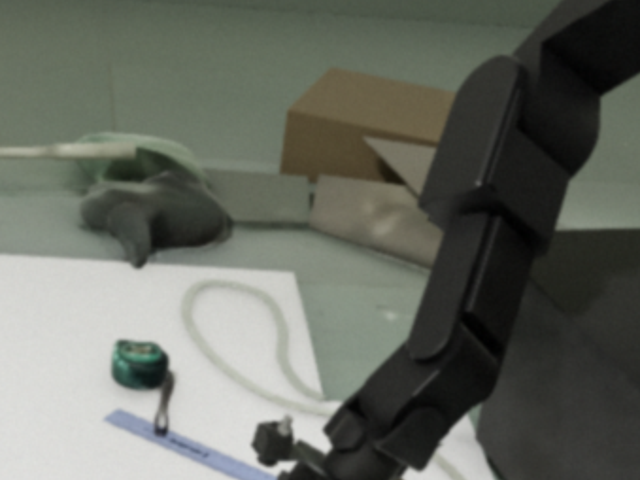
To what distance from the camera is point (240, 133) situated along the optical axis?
8.147 feet

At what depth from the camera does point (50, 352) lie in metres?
1.771

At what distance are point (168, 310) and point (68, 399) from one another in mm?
248

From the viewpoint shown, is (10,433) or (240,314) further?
(240,314)

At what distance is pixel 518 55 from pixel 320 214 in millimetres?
730

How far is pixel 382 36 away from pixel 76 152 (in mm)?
1067

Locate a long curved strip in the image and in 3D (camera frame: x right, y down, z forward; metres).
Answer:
(199, 286), at (-0.149, 0.057, 1.959)

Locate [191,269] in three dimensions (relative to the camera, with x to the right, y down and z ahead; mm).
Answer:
(-163, 37, 2013)

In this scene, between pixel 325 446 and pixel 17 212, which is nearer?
pixel 325 446

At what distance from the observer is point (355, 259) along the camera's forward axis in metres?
2.110

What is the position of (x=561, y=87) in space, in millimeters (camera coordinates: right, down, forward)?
(219, -139, 1470)

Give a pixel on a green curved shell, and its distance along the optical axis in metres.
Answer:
(110, 167), 2.178 metres

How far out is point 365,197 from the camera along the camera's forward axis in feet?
7.210

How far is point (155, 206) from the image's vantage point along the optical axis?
6.777ft

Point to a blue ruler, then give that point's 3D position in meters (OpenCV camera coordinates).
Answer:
[125, 420], at (-0.204, 0.189, 1.658)

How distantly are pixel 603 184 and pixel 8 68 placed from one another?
0.983 metres

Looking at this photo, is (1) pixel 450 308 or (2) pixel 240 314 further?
(2) pixel 240 314

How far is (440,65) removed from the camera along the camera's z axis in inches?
115.20

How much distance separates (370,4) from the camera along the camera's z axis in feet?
10.325

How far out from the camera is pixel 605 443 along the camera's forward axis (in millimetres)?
1426
